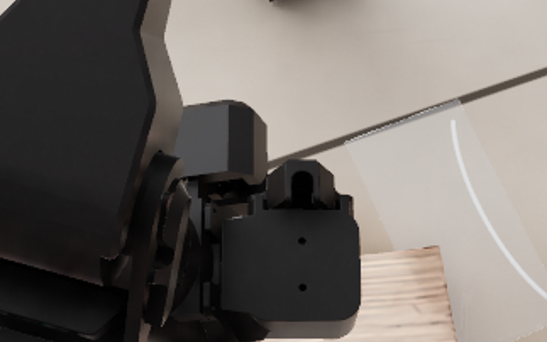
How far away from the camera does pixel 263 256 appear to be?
48.7cm

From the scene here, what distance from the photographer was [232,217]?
50.6 cm

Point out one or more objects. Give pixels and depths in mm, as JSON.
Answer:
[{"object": "clear plastic bag", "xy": [436, 168], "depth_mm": 742}]

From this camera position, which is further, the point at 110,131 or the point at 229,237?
the point at 229,237

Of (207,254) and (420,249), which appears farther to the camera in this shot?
(420,249)

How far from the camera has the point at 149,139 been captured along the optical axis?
0.360m

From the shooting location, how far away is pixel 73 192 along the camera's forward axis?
354 millimetres

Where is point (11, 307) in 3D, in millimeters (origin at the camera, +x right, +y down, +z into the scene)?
(-87, 45, 394)

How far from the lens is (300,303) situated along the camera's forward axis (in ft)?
1.573

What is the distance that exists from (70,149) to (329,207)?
164mm

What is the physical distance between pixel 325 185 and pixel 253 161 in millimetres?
58

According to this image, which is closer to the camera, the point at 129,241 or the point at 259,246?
the point at 129,241

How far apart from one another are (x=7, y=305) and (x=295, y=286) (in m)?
0.131

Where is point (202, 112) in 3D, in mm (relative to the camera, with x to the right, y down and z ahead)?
(-33, -27, 552)

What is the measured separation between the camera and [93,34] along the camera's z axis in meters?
0.359

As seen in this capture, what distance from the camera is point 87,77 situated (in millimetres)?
358

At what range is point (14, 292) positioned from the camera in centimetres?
39.6

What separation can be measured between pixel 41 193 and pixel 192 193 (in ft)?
0.631
